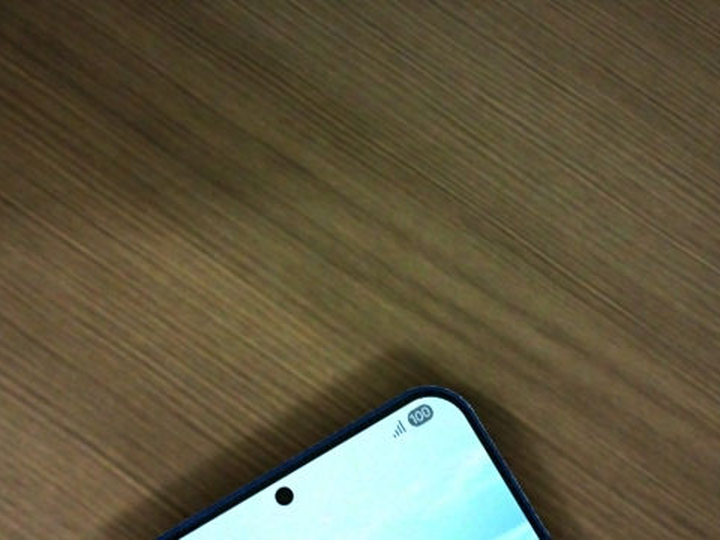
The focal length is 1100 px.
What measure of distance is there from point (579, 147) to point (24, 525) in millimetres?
136

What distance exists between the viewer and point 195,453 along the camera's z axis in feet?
0.671

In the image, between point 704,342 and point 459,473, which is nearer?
point 459,473

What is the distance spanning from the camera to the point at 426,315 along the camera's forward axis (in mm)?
220

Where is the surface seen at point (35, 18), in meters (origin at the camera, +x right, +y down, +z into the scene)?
(-0.066, -0.051, 0.224)

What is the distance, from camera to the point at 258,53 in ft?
0.757

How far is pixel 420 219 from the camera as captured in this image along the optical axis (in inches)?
8.90

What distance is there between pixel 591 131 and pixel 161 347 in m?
0.104

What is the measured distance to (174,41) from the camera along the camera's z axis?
228 mm

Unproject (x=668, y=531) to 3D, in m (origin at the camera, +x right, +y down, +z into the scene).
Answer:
(0.061, 0.052, 0.216)

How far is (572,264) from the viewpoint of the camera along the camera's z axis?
22.9 cm

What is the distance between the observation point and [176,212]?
217 mm

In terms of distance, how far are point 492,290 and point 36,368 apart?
0.091 meters

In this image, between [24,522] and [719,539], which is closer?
[24,522]

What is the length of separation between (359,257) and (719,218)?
0.081m

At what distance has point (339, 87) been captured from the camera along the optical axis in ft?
0.760

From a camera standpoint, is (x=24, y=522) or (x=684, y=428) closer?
(x=24, y=522)

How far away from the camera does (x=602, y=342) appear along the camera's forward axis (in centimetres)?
22.5

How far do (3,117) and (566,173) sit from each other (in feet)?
0.382

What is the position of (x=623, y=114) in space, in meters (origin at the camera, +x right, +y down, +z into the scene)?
(0.058, -0.034, 0.242)
